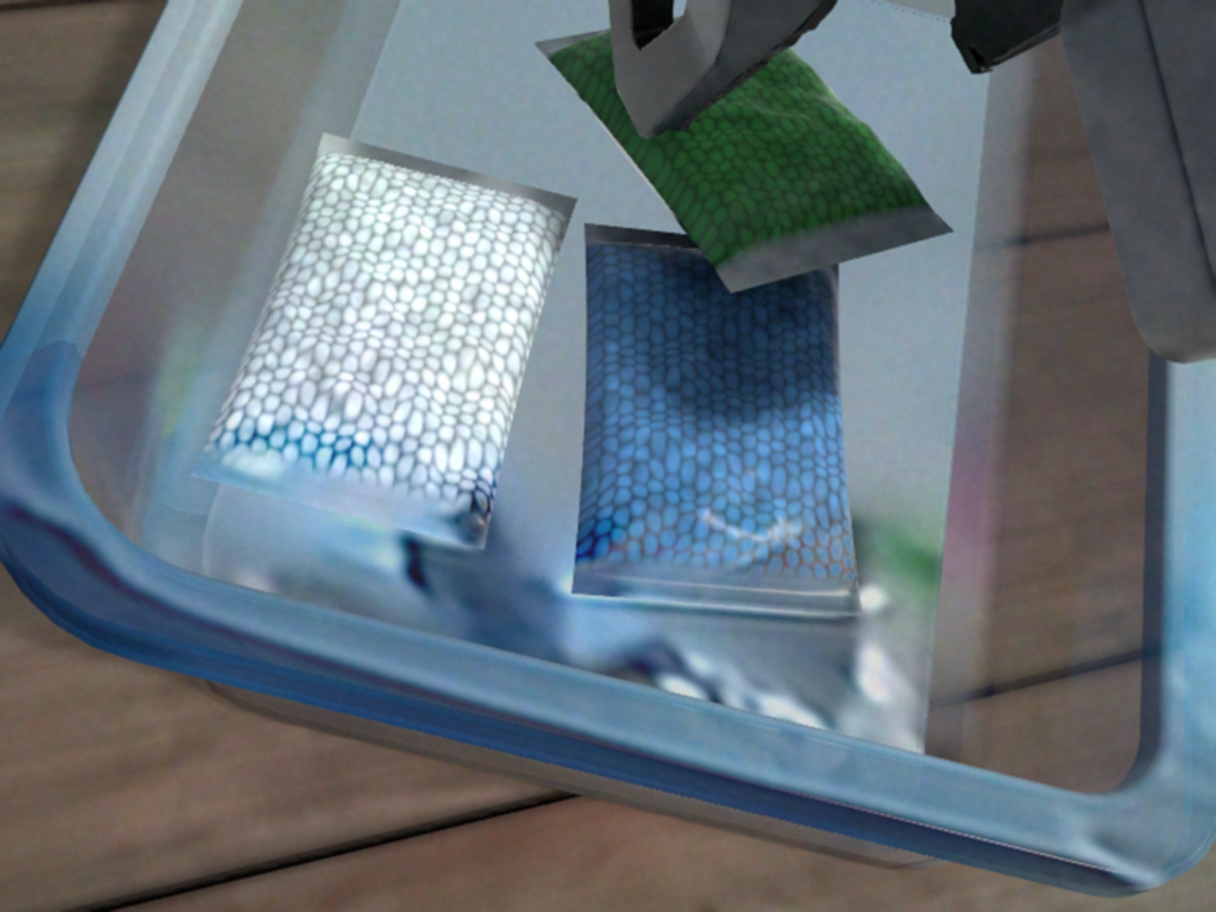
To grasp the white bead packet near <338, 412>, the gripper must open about 1.7in.
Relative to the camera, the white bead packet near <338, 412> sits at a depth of 8.9in.
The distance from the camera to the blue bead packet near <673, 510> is 9.0in.
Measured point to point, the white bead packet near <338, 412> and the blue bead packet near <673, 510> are 2.1in apart.
